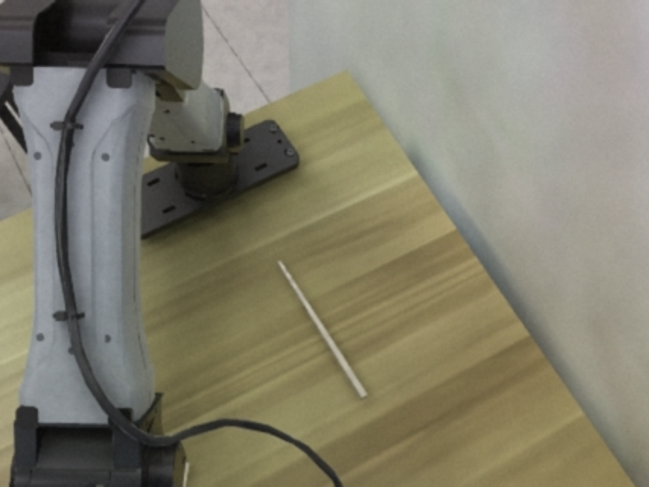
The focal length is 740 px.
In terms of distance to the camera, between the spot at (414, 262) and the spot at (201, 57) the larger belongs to the spot at (414, 262).
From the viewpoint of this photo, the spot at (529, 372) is 72.9 centimetres away.
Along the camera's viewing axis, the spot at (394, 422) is 70.1 centimetres out.
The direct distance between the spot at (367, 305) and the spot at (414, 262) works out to 7.1 centimetres.
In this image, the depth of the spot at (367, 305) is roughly 76.0 centimetres.
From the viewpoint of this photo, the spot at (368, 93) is 89.6 centimetres away.
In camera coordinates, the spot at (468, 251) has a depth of 79.4 centimetres.
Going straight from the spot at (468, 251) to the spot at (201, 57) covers 41.7 centimetres.
